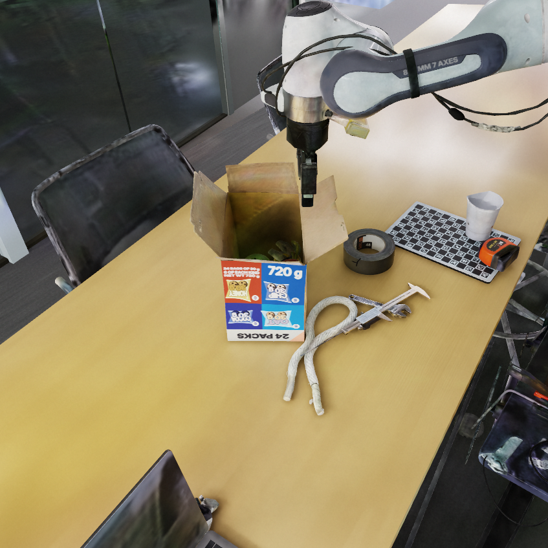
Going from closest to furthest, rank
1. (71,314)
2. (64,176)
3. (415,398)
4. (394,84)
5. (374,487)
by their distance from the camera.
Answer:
(394,84) → (374,487) → (415,398) → (71,314) → (64,176)

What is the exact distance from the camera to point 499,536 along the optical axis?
5.354 ft

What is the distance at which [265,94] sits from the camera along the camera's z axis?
3.247 ft

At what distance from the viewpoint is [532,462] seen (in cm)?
102.0

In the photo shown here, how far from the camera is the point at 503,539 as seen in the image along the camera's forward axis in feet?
5.354

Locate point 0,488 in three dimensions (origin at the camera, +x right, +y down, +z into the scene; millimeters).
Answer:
(-484, 378, 1020)

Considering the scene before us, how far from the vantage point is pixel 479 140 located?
1821mm

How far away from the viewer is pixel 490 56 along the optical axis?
765mm

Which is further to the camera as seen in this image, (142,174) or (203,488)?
(142,174)

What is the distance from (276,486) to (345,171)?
1029 mm

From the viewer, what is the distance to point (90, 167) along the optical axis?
1.491 metres

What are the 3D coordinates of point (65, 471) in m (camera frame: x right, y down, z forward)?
(-0.375, 0.356, 1.035)

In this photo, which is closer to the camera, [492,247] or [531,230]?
[492,247]

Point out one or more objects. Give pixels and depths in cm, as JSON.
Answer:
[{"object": "cardboard snack box", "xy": [278, 286], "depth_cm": 111.6}, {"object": "tape roll", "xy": [374, 237], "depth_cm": 141.8}, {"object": "silver calipers", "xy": [375, 312], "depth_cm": 126.0}]

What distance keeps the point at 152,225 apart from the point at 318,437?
0.845m

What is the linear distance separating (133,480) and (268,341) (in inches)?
15.32

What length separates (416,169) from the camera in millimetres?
1714

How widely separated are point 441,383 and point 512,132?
1.088 m
